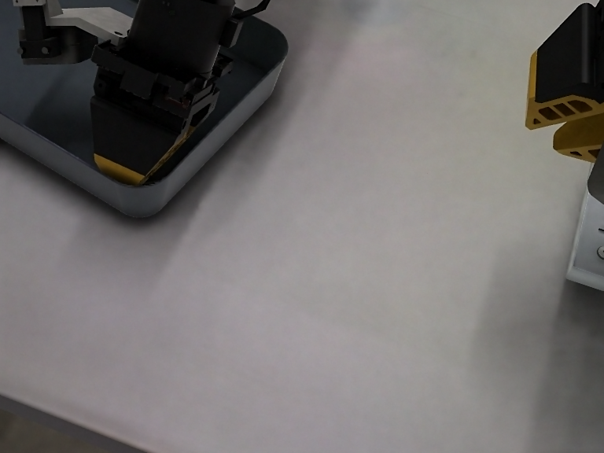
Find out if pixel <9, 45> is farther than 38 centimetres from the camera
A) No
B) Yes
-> B)
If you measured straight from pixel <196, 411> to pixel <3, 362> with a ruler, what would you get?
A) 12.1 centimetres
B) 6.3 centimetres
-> A)
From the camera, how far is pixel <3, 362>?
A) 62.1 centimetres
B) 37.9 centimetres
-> A)
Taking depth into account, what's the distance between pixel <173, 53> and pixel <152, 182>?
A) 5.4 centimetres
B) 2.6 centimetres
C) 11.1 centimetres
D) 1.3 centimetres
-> C)
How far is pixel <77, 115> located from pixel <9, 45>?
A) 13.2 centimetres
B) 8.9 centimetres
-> B)
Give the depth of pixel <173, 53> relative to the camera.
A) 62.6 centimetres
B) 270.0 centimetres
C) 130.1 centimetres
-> A)
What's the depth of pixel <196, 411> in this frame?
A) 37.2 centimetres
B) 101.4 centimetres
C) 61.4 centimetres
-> C)
